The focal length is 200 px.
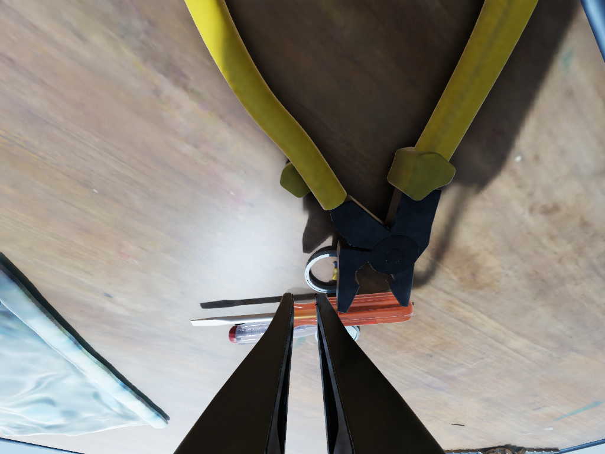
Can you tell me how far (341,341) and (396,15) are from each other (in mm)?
125

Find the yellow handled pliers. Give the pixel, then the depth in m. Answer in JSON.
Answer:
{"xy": [472, 77], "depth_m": 0.069}

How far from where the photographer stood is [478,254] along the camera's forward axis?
129 millimetres

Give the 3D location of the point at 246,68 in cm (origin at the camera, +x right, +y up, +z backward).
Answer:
(-2.0, 5.5, -6.9)

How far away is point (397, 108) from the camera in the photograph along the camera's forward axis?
0.297 ft

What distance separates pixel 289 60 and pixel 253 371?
0.116 m

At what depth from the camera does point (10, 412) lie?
0.206 meters

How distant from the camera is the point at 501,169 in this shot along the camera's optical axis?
0.338ft

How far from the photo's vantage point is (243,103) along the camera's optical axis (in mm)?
74

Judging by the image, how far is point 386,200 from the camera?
0.367 feet

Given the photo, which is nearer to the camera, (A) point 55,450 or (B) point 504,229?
(B) point 504,229

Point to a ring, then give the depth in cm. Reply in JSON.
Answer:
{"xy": [332, 253], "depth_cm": 12.4}

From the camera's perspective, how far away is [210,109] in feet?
0.300

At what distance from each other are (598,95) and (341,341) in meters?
0.155

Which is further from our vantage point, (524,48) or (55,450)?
(55,450)

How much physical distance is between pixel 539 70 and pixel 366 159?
3.03 inches

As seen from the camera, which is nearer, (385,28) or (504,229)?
(385,28)

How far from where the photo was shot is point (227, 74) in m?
0.070

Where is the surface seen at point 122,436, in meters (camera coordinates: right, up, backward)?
(-0.270, -0.315, -0.295)
